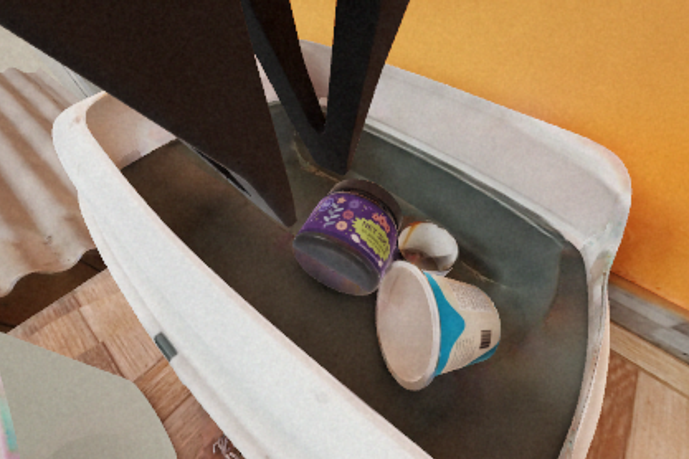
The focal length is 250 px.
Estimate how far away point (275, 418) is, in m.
0.091
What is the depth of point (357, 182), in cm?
26.2
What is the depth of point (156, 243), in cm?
11.6
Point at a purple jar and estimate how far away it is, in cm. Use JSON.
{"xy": [346, 240], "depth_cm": 21.7}
